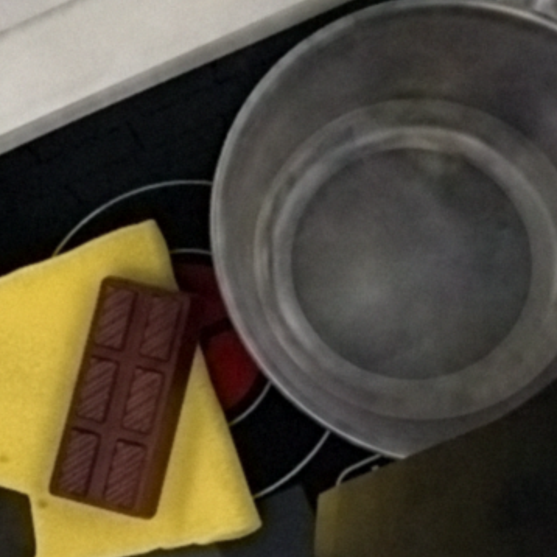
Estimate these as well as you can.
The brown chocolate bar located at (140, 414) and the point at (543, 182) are 14.2 cm apart.
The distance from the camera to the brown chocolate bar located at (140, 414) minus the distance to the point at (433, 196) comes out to -3.3 cm.
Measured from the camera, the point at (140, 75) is 22.3 cm away.
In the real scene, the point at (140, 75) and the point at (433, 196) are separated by 10.6 cm, point to point.
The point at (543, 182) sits 21.1 cm from the camera.
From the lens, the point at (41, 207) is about 21.4 cm away.
